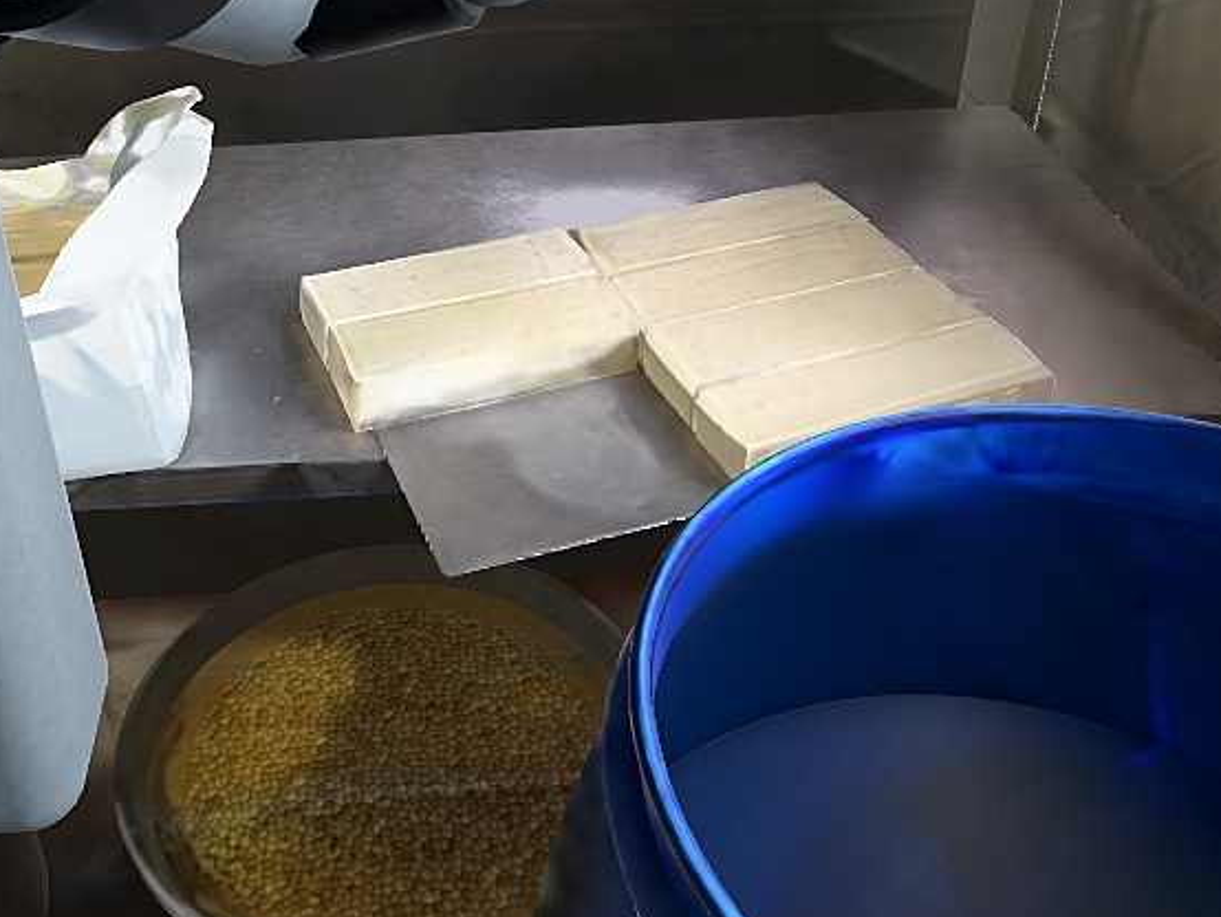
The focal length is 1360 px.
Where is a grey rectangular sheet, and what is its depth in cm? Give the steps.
Location: (618, 468)
Opposite edges: (410, 505), (691, 432)
Apparent size = √((691 - 410)² + (505 - 432)²) = 290 px
True size ≈ 20.7 cm
Depth = focal length · true size / apparent size = 1360 · 20.7 / 290 = 97.1 cm
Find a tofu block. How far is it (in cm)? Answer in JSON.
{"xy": [710, 225], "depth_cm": 112.1}
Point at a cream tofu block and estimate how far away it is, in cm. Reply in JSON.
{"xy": [741, 331], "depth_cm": 98.4}
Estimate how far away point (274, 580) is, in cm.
156.4
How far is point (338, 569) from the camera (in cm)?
159.2
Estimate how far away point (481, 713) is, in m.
1.435
